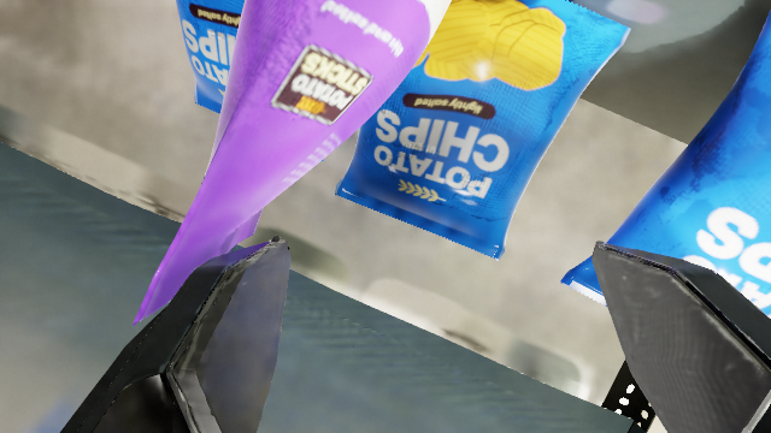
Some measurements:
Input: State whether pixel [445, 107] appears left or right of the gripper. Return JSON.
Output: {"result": "right"}
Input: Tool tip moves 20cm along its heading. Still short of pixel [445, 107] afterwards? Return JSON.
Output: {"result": true}
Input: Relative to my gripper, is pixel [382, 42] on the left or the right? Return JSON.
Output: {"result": "left"}
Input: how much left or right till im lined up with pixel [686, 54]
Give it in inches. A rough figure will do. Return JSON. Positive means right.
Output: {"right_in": 9}
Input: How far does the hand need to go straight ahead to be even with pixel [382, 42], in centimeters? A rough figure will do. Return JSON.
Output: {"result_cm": 10}
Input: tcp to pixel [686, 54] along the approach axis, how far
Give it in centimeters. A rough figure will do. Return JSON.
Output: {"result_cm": 26}
